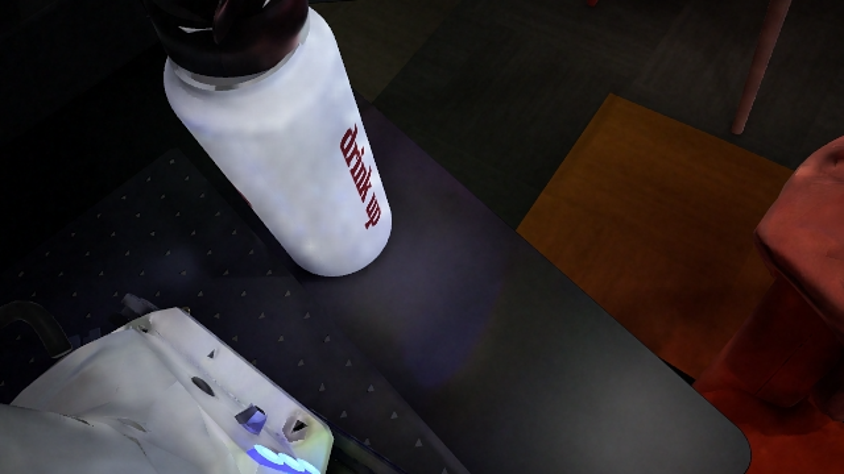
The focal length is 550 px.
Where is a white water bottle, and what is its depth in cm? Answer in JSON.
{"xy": [293, 183], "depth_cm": 30.9}
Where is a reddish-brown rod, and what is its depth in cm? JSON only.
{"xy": [764, 53], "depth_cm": 128.7}
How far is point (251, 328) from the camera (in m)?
0.418
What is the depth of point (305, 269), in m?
0.440
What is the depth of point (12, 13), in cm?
48.4
